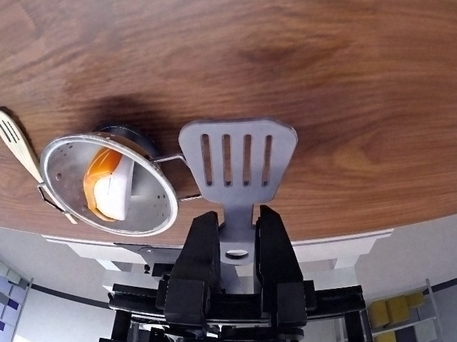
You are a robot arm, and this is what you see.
the wooden slotted spatula at pixel (28, 157) sideways correction (centimetres; positive means right) = -18.1
the silver colander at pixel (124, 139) lateral position vs fingertips (centimetres; positive means right) = -6.4
TCP approach offset of the wooden slotted spatula at pixel (28, 157) (centimetres) = 6.1
the silver colander camera range (centimetres) = 14.2
